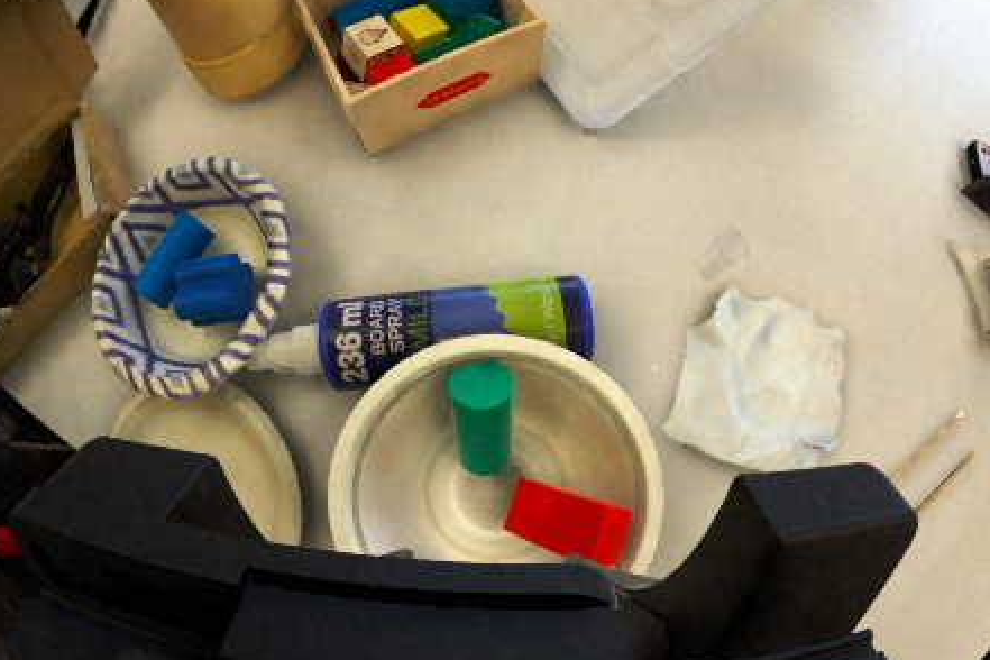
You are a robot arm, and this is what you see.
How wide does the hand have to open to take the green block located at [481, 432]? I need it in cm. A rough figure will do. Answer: 3 cm
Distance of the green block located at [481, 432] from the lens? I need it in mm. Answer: 233 mm
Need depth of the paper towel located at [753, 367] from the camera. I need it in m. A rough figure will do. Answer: 0.30 m
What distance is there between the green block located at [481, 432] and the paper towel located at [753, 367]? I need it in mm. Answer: 174 mm
